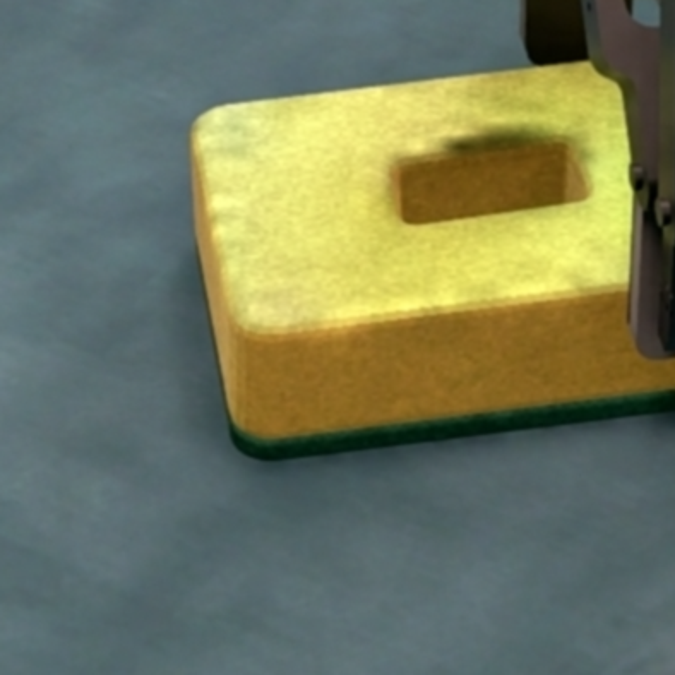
Point (298, 161) appears at a camera distance of 62cm.
The depth at point (617, 43) is 55cm.
Going straight from point (617, 43) to point (256, 105) covers 11cm.
In this image, the depth of point (554, 52) is roughly 65cm.
Point (297, 122) lies at roughly 63cm from the camera.
